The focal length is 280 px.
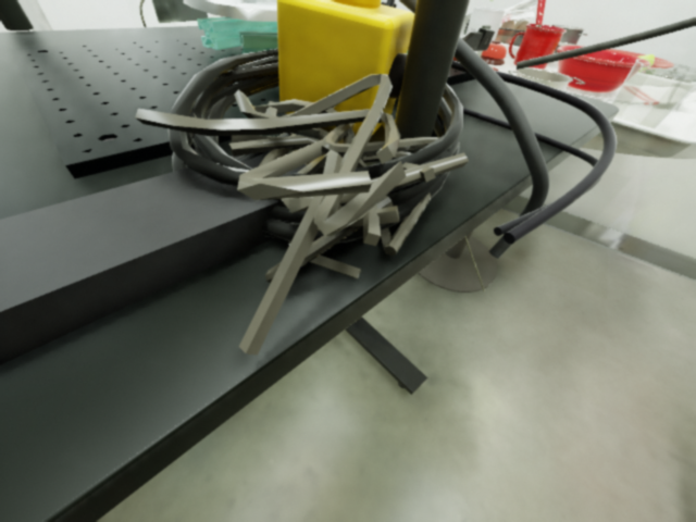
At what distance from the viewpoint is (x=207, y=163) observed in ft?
0.383

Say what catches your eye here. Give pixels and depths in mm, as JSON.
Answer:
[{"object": "black cables", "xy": [255, 71], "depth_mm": 210}, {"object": "red cup", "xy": [529, 48], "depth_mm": 692}, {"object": "thick cable", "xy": [543, 186], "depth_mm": 185}]

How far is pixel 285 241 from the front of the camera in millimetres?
132

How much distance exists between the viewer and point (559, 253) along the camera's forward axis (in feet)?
4.442

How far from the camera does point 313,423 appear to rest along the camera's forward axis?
0.782 metres

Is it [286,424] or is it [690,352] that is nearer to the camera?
[286,424]

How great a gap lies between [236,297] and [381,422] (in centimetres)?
82.7

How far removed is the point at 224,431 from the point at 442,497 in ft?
1.884

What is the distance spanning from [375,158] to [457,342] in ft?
3.146

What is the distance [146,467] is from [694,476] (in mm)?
1304

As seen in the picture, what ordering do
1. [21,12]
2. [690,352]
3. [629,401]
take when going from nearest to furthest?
1. [21,12]
2. [629,401]
3. [690,352]

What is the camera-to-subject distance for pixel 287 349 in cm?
9.6

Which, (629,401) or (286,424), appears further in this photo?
(629,401)

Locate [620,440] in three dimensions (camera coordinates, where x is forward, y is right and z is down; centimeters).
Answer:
(80.7, 77.5, 51.2)

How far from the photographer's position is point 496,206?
0.595ft

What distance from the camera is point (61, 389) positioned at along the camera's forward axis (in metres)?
0.082

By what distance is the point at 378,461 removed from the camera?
732 mm

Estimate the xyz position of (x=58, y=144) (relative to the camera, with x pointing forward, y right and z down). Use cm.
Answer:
(16.4, -16.8, -6.8)
